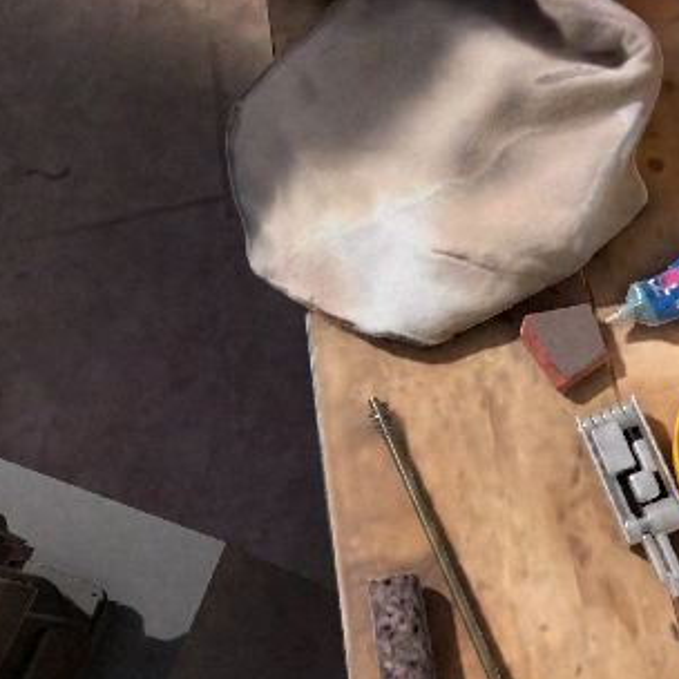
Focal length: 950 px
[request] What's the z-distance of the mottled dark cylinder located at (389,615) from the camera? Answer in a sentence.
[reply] Along the camera's viewing axis, the mottled dark cylinder located at (389,615) is 16.4 inches out.
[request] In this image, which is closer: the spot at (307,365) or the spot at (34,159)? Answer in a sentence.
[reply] Comparing how far the spot at (307,365) and the spot at (34,159) are from the camera, the nearer is the spot at (307,365).
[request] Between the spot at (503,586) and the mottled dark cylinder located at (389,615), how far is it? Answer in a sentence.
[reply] The spot at (503,586) lies at a distance from the mottled dark cylinder located at (389,615) of about 2.1 inches.
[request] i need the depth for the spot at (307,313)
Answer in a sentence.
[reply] Seen from the camera, the spot at (307,313) lies at a depth of 20.5 inches.
